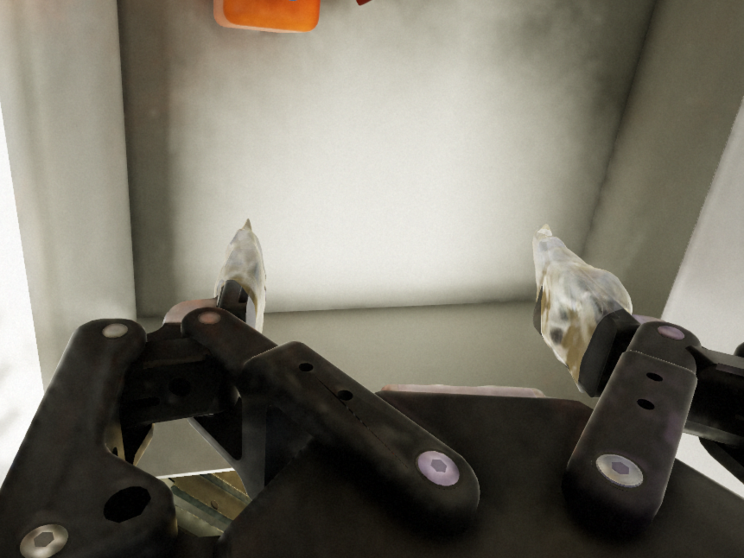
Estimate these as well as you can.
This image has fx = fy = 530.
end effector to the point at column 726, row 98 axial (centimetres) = 23
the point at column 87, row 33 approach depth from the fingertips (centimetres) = 8
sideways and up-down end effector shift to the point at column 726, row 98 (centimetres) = right 28, then up 1
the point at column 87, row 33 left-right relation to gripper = left
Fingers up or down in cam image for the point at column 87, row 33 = up
